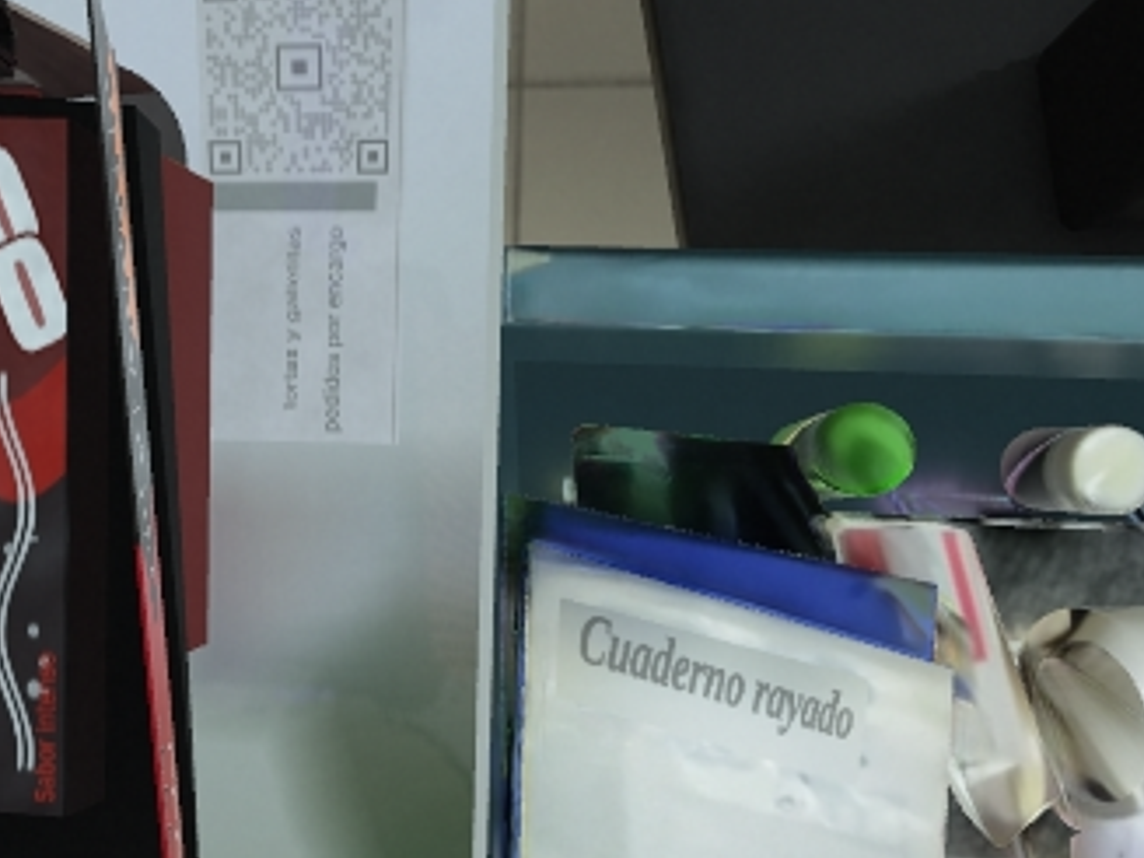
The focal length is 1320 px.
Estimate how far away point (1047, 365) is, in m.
0.354
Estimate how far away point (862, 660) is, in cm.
30.2
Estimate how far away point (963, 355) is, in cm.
33.9
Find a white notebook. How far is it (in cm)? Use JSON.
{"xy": [809, 691], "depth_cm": 30.5}
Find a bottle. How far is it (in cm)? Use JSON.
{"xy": [1079, 457], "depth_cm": 31.9}
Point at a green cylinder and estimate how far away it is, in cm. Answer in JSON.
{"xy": [844, 460], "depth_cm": 32.0}
